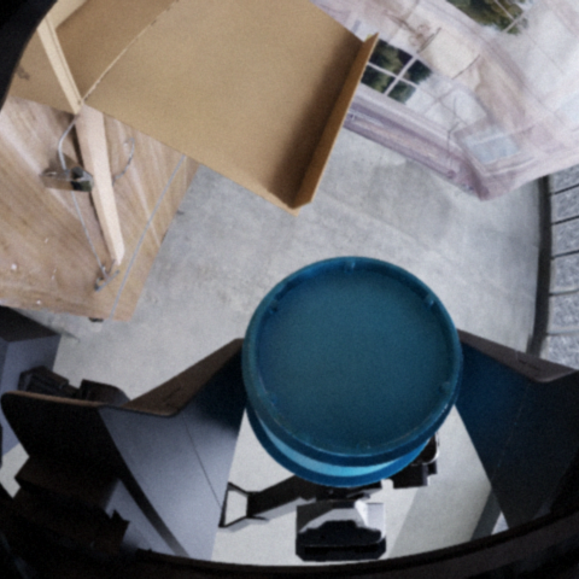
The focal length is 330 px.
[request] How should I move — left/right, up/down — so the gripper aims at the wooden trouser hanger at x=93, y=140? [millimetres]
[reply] Left by 196mm, up by 106mm.
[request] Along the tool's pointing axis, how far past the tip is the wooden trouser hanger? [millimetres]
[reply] 152mm.
